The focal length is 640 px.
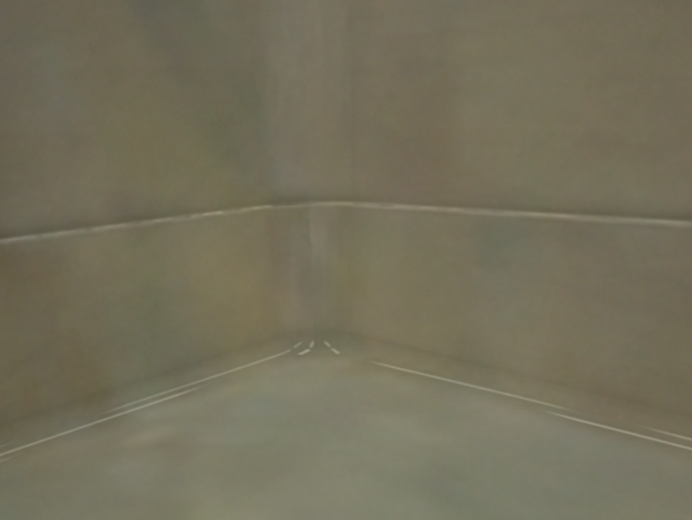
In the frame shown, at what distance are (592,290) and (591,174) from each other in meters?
0.025

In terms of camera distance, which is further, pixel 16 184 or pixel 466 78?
pixel 466 78

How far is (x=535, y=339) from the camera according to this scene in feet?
0.473

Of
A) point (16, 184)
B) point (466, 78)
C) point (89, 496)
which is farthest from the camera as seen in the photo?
point (466, 78)

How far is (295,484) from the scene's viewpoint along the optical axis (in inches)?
4.45

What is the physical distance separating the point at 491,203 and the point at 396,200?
0.093 ft

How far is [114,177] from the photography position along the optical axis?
0.486 ft

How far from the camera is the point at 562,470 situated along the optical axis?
4.54 inches

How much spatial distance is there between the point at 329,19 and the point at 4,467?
13.6 cm

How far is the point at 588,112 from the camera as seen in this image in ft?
0.440

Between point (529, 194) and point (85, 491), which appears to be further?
point (529, 194)

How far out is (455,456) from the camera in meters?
0.121

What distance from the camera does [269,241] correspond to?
0.587ft

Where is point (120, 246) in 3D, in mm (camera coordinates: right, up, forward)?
(-52, 3, 147)

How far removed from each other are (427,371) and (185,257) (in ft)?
0.223

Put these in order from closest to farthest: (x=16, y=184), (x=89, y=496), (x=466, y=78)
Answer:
(x=89, y=496) → (x=16, y=184) → (x=466, y=78)

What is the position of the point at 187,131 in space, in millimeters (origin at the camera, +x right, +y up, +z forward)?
(-40, 33, 162)

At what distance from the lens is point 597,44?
0.132 m

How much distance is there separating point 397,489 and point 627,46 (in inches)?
3.80

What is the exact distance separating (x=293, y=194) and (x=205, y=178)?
1.12 inches

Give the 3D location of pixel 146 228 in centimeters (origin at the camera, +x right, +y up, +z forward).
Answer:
(-4.7, 0.7, 15.2)

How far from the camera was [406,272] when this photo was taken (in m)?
0.167

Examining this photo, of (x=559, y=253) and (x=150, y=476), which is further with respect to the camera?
(x=559, y=253)
